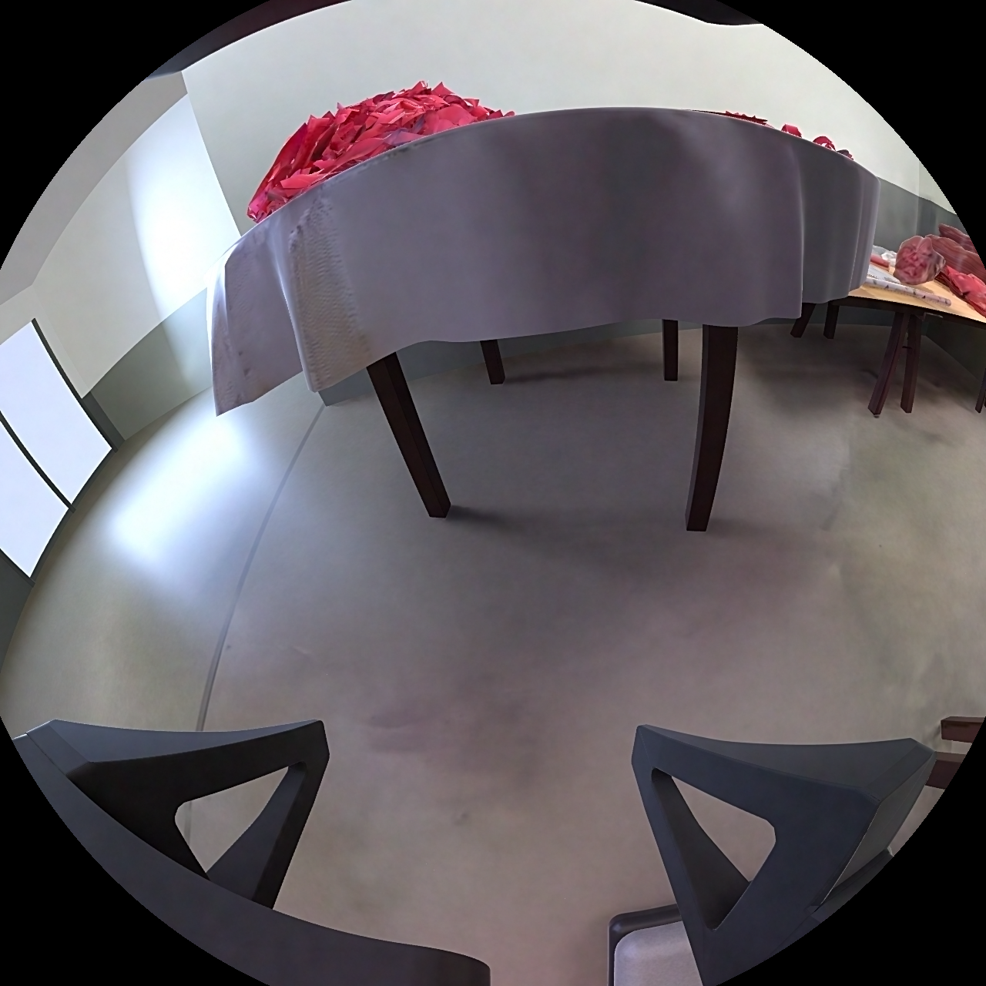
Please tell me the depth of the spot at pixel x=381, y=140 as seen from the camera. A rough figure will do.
19 centimeters
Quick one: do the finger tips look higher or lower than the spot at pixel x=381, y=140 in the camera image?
lower
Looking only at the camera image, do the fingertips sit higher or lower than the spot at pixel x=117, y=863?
higher
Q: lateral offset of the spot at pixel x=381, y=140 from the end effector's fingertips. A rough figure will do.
8 centimeters to the left
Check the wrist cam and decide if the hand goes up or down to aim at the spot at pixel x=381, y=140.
up
